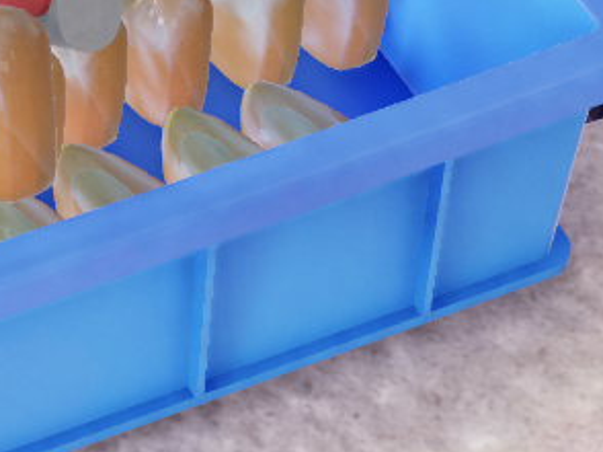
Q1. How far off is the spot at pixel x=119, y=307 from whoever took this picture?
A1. 1.22 m.

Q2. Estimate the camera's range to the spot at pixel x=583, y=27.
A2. 1.25 m.

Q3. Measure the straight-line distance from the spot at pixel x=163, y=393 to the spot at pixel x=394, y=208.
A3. 0.09 m.

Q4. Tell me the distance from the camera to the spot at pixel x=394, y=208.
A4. 1.25 m.

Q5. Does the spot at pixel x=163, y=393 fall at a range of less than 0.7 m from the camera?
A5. No.

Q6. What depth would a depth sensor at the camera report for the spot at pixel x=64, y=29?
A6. 1.11 m.

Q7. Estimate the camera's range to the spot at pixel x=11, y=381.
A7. 1.22 m.

